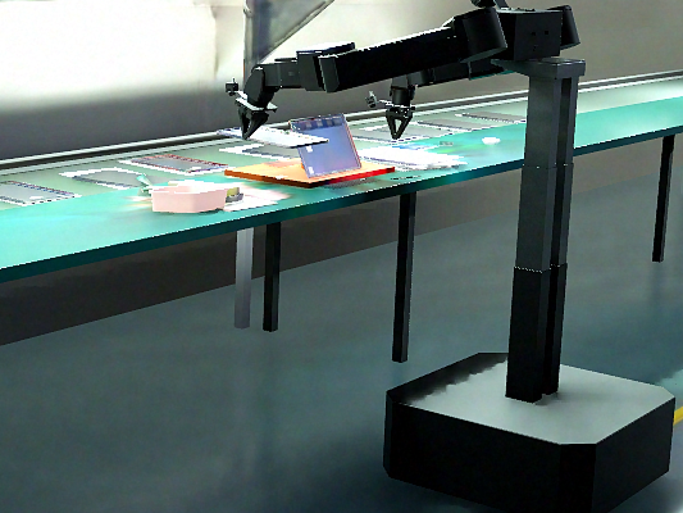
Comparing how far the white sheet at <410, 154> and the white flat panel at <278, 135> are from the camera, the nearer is the white flat panel.
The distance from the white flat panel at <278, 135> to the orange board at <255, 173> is eighteen centimetres.
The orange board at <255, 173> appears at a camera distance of three hundred ninety-seven centimetres.
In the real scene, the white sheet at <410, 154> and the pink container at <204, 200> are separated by one hundred nine centimetres, point to point.
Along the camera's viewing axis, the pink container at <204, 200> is three hundred forty-eight centimetres out.
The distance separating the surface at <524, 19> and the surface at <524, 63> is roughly eleven centimetres.
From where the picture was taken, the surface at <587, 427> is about three hundred fifty-eight centimetres away.
